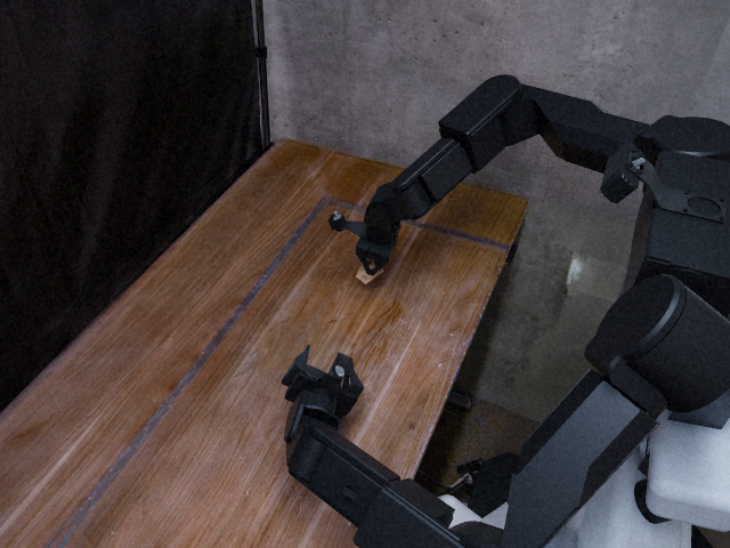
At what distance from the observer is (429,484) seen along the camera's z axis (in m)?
2.005

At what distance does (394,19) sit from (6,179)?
37.06 inches

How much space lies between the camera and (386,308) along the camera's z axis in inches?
53.58

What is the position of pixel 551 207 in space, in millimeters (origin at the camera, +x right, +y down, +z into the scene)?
(484, -173, 1650)

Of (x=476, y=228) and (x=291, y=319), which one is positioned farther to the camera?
(x=476, y=228)

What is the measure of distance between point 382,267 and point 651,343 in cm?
70.7

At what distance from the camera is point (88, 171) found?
1215 mm

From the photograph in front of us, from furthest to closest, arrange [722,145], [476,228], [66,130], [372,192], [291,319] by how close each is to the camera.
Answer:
[372,192]
[476,228]
[291,319]
[66,130]
[722,145]

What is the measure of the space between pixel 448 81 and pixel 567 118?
0.522m

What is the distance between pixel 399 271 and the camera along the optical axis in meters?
1.449

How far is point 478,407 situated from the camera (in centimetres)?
222.5

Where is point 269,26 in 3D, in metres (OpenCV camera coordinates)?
(-0.256, -0.663, 1.688)

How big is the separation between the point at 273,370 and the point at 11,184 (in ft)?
1.866

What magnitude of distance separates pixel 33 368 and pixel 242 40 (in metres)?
0.933

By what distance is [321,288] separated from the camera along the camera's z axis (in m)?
1.405

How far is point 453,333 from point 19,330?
83.9 cm

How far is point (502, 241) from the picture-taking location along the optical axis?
153.2cm

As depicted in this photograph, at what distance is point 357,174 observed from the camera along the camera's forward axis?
1.736 metres

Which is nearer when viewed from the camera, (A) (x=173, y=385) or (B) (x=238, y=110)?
(A) (x=173, y=385)

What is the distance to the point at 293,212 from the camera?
5.265 ft

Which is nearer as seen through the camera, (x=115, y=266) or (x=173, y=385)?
(x=173, y=385)

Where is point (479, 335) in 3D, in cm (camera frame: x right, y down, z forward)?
(37.1, 19.8, 205.4)

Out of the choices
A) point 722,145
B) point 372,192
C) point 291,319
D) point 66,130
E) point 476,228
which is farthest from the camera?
point 372,192
